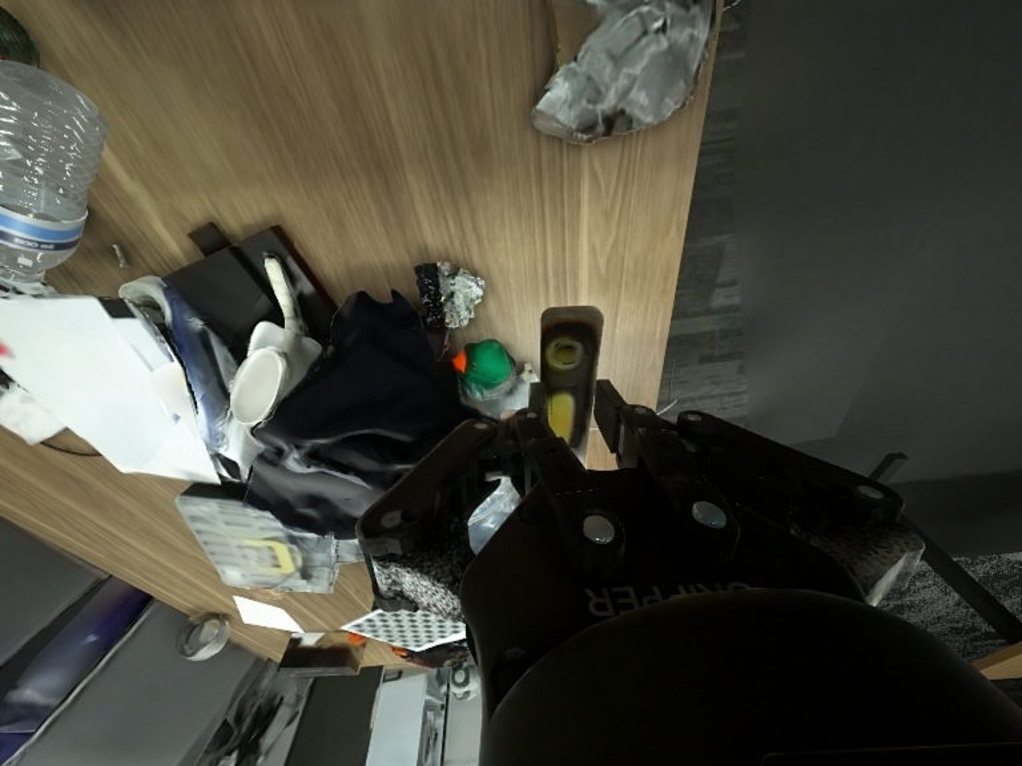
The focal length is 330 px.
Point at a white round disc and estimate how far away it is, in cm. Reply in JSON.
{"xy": [254, 387], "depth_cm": 34.6}
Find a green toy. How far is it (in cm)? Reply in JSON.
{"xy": [477, 359], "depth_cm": 40.4}
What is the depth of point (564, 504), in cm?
7.3
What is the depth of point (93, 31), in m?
0.260
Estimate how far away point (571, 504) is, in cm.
7.3
